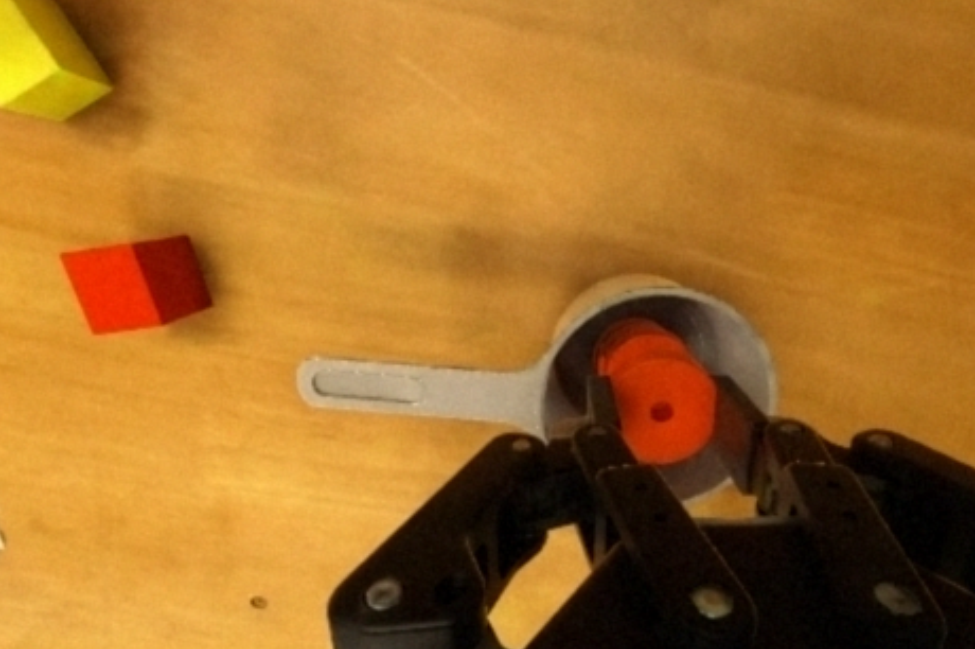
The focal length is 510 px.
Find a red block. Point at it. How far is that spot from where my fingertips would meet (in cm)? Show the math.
Where the fingertips would meet: pixel (659, 403), depth ≈ 17.2 cm
Red block: pixel (172, 291), depth ≈ 20.6 cm
Forward = object depth − fingertip depth = 20.6 − 17.2 = 3.4 cm
Right of the fingertips ≈ -18.8 cm
Down from the fingertips ≈ -3.9 cm
Straight-line distance = √(forward² + right² + down²) = √(3.4² + (-18.8)² + (-3.9)²) = 19.5 cm
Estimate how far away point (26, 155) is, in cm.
21.1
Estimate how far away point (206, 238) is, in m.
0.222
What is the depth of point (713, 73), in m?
0.205
